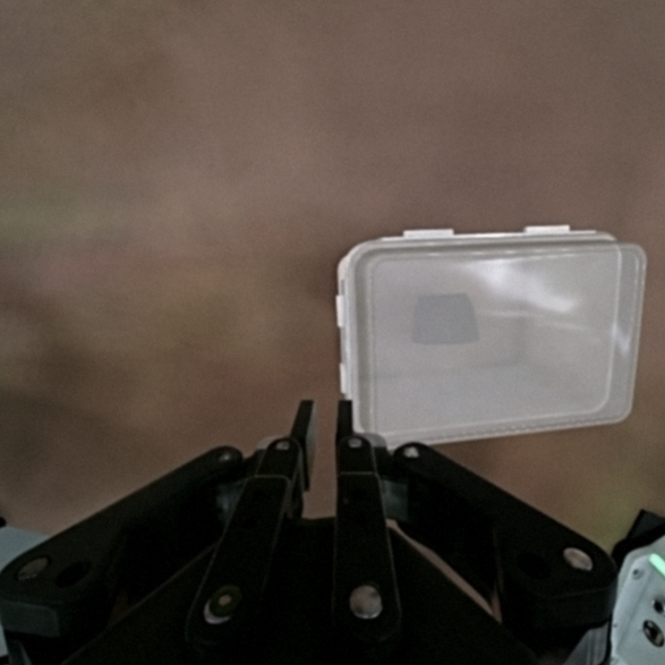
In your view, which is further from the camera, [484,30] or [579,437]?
[579,437]

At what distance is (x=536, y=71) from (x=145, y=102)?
374 mm

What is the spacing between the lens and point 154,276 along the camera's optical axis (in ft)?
1.05

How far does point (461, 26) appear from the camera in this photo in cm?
29.3

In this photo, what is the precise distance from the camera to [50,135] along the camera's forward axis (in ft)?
0.93

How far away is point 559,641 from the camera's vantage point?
67mm

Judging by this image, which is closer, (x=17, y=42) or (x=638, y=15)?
(x=17, y=42)

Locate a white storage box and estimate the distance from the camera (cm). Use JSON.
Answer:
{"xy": [489, 368], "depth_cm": 23.0}

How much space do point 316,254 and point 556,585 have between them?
0.30 metres

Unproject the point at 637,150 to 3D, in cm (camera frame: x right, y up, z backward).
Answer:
(33.2, 20.0, -33.8)

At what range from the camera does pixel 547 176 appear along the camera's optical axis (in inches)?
13.17

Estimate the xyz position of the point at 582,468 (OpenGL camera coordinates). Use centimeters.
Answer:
(31.3, -16.5, -42.2)

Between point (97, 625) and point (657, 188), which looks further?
point (657, 188)

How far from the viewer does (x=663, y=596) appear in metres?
0.42

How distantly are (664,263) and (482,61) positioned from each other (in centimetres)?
31.0

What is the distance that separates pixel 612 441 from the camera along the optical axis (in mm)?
418

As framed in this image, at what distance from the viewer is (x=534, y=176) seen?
1.092ft

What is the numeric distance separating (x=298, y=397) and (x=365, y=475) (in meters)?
0.27
